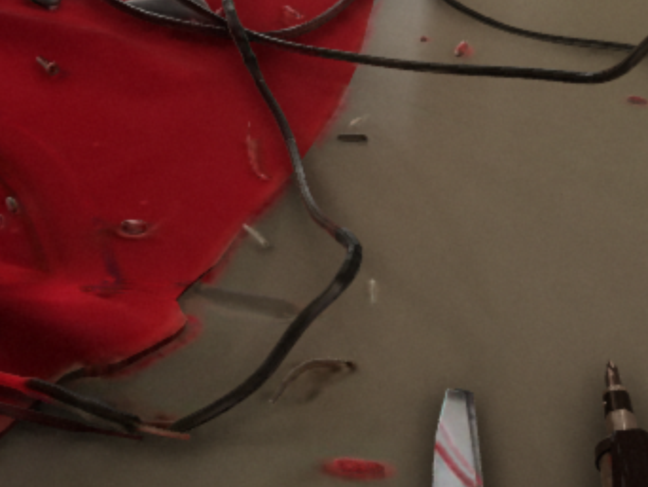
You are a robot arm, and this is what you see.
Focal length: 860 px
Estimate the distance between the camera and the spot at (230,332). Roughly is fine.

26 cm

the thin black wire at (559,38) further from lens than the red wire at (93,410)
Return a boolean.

true

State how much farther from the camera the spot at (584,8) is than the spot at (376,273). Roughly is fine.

13 cm

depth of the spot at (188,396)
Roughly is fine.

24 cm

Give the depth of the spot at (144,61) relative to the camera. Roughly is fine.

34 cm

